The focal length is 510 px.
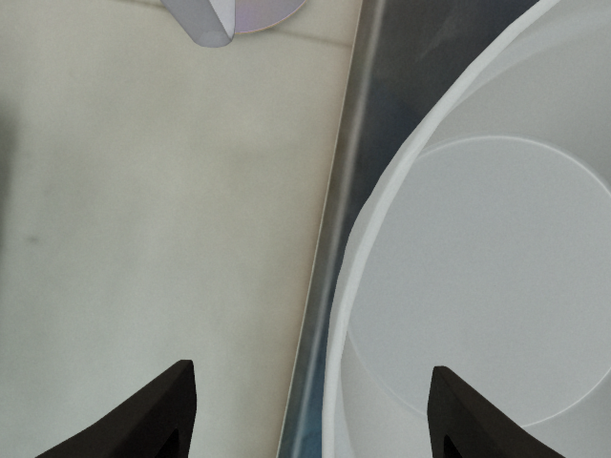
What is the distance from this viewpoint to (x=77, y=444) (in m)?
0.075

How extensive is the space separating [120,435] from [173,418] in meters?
0.022

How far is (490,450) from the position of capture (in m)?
0.078

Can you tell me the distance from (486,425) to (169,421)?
5.7 cm

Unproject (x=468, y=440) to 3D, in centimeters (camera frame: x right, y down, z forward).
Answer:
(2.8, 3.7, 8.8)

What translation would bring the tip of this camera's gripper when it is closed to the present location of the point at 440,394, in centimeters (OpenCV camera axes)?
(2.7, -0.1, -1.1)

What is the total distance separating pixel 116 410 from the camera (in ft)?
0.282

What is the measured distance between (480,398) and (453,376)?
0.011m

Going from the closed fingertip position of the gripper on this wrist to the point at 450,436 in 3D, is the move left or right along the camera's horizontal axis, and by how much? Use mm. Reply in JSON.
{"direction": "right", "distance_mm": 26}

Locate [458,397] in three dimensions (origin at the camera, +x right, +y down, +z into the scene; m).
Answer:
(0.029, 0.031, 0.094)

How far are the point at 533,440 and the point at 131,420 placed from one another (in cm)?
6.3

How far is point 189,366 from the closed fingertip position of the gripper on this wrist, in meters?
0.028

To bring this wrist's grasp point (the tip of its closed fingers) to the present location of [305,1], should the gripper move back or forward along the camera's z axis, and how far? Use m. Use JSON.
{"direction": "forward", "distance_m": 0.316}

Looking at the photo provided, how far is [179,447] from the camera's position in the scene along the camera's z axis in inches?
4.10

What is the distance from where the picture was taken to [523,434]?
0.261 feet

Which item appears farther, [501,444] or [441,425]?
[441,425]

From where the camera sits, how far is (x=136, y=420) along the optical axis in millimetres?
83

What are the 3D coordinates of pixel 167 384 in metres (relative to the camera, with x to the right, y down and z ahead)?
(-0.026, 0.030, 0.098)

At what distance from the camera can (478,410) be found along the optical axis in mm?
88

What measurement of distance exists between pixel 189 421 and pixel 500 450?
66mm

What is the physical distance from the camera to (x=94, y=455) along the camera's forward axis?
72 millimetres

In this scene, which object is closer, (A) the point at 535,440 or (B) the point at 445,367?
(A) the point at 535,440

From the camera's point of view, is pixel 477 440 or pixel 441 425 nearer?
pixel 477 440

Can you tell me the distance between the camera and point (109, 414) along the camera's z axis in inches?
3.33
